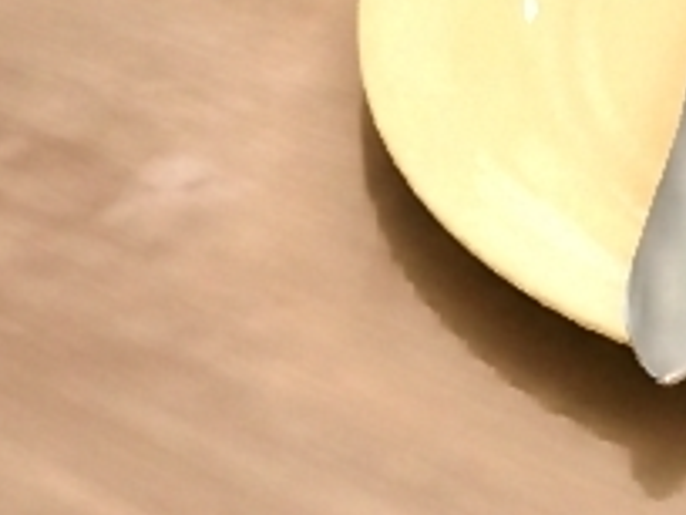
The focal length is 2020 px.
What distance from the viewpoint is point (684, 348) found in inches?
12.49

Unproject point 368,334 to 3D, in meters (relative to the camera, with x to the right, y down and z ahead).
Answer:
(0.005, 0.014, 0.365)

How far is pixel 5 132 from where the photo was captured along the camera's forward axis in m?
0.43

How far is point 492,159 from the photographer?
14.38 inches

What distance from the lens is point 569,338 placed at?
1.163 ft

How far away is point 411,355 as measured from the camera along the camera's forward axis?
0.36 m

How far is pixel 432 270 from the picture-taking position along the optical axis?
1.224 ft

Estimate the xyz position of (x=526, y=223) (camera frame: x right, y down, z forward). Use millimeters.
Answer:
(32, -6, 350)

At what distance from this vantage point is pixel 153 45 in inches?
17.17

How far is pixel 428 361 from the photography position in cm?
35.8

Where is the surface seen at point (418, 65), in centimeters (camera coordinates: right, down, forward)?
(1.4, -3.6, 38.5)

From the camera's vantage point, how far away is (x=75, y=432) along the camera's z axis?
1.197 ft
